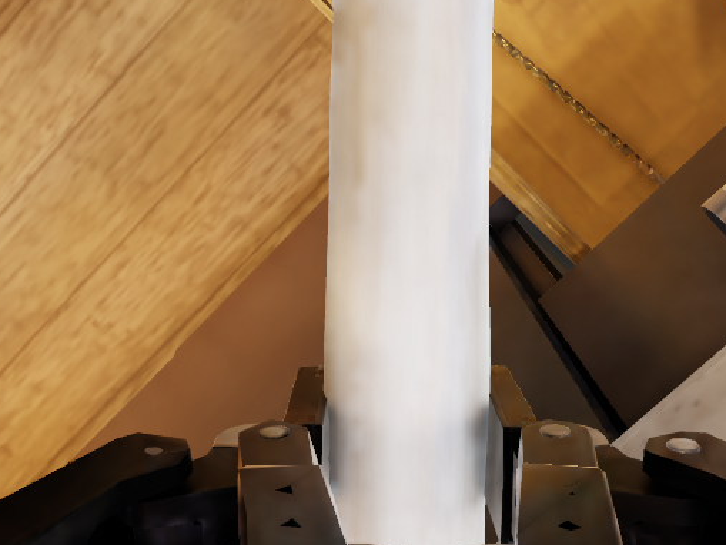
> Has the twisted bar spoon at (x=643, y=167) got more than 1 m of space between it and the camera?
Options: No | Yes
No
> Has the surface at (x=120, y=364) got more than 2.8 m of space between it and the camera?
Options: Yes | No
No
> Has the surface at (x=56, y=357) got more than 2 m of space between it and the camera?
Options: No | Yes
No
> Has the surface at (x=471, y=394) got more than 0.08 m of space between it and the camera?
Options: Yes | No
Yes
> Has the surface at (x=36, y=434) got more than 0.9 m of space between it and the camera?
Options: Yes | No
Yes
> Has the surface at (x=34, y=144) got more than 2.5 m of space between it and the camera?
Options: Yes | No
No
